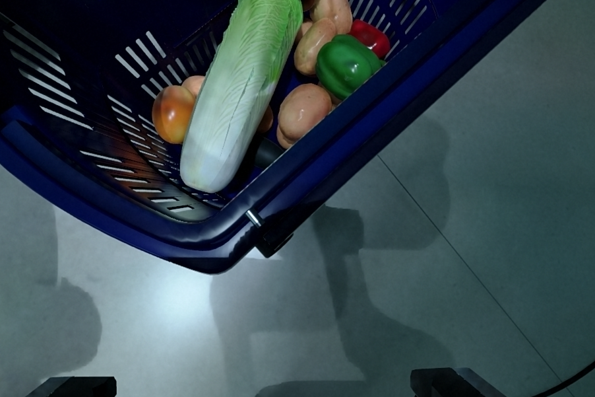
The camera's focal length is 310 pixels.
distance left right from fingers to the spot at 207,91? Approximately 6.9 cm to the left.
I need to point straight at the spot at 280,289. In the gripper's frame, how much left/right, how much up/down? To center the spot at 280,289 on the tool axis, the gripper moves 2.5 cm to the right and 8.5 cm down.
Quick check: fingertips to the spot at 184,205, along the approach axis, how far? Roughly 18.9 cm.
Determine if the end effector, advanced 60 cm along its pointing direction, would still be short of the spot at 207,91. No
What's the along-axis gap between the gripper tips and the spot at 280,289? Estimated 43.8 cm.
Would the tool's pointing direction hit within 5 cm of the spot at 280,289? No
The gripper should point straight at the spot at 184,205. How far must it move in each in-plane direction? Shift it 7.2 cm to the left and 5.3 cm up.
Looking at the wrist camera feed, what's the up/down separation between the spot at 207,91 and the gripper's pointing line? Should be 18.9 cm up.
